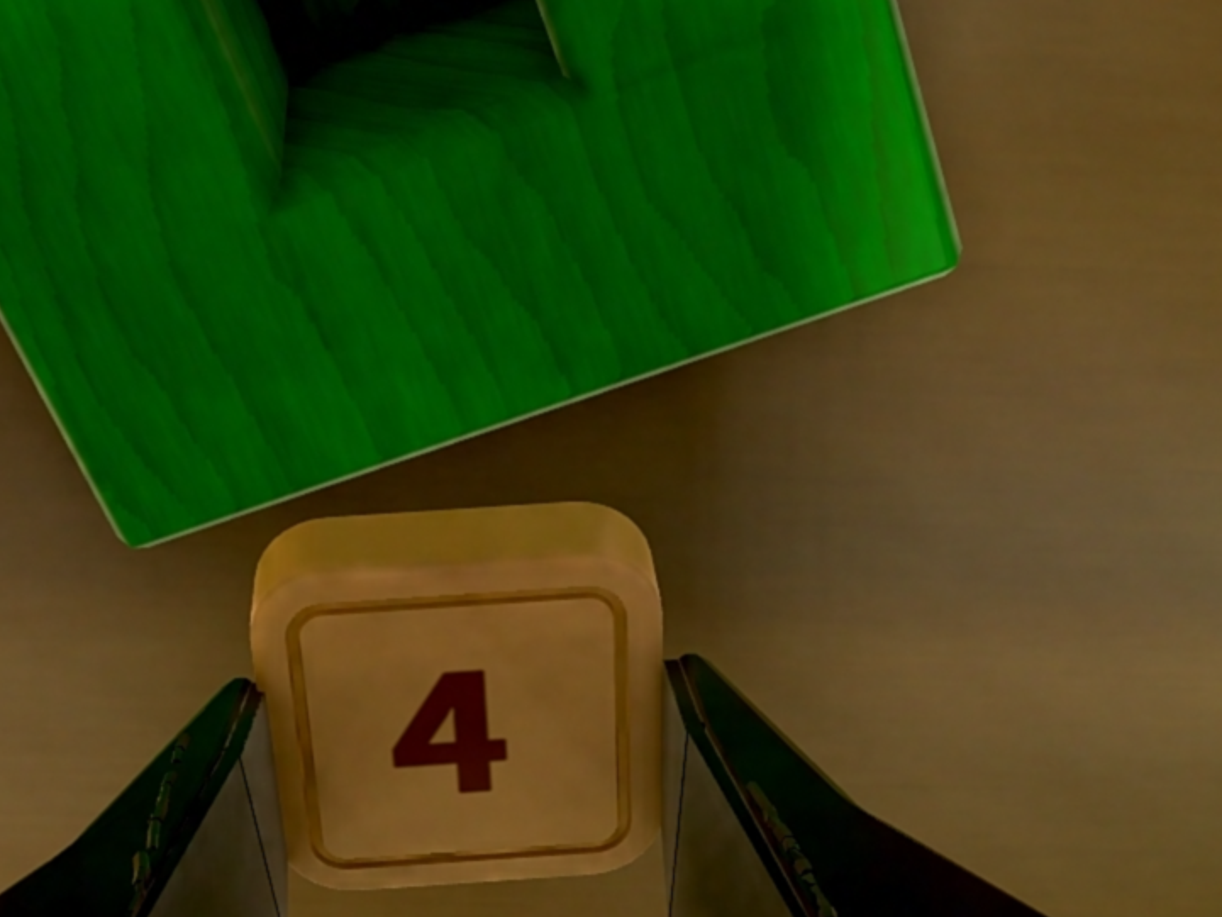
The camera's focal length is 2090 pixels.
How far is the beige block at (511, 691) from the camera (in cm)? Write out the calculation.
Actual size ≈ 2.7 cm
Opposite edges: (267, 708), (662, 682)
Apparent size = √((662 − 267)² + (708 − 682)²) = 396 px
Distance from the camera = focal length × actual size / apparent size = 2090 × 2.7 / 396 = 14.2 cm
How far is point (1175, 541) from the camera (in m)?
0.230
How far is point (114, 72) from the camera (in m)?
0.158
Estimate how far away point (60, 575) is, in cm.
22.4
